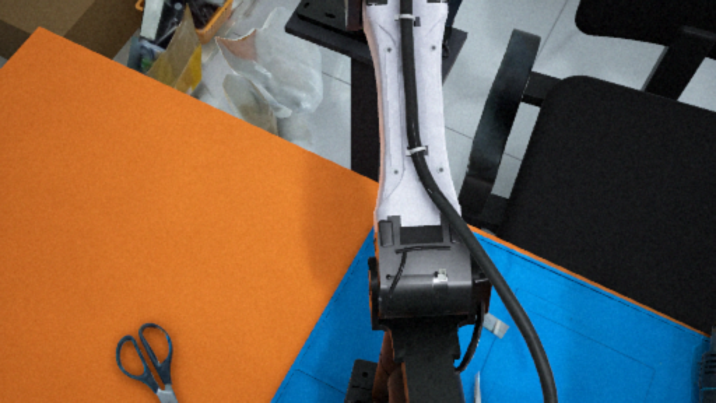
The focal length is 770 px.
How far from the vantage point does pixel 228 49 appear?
5.482 feet

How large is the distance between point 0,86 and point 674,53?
1.016 meters

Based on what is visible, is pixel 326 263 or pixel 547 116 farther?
pixel 547 116

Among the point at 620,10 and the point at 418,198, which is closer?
the point at 418,198

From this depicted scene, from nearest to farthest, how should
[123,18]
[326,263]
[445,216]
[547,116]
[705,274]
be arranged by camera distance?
[445,216] < [326,263] < [705,274] < [547,116] < [123,18]

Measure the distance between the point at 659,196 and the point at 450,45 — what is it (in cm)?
48.0

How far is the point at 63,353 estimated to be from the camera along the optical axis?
832 millimetres

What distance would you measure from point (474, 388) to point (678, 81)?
0.769 meters

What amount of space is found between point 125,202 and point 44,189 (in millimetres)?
100

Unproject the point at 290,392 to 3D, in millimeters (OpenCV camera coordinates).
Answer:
(-71, 200, 811)

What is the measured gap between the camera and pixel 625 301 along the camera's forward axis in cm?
85.6

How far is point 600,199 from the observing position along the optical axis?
1.247m

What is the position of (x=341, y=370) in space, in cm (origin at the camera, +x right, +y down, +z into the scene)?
(-1.7, 17.9, 82.2)

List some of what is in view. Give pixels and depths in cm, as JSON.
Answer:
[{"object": "clear plastic bag", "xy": [278, 63], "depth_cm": 161.8}, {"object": "black handled scissors", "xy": [164, 372], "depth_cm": 81.3}, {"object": "orange basket", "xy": [206, 35], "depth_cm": 182.1}]

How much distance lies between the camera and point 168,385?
2.662 feet

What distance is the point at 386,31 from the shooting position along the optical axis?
572 millimetres

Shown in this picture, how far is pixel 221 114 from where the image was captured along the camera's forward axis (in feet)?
3.186

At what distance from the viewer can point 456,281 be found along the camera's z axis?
0.556 metres
